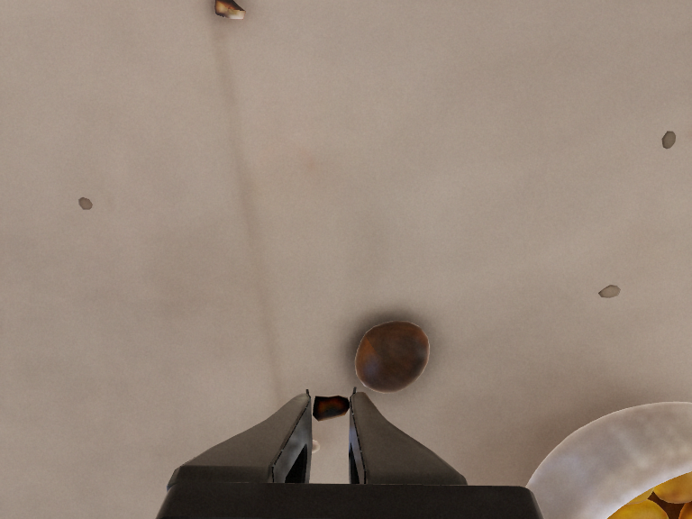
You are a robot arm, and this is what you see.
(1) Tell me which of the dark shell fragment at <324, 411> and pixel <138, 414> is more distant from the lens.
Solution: Pixel <138, 414>
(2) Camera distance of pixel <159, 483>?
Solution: 234 mm
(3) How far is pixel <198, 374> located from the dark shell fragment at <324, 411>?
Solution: 62 mm
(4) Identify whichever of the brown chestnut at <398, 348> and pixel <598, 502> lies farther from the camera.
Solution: The brown chestnut at <398, 348>
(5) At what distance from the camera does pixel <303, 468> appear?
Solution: 167 mm
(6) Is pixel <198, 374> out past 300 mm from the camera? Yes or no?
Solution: No
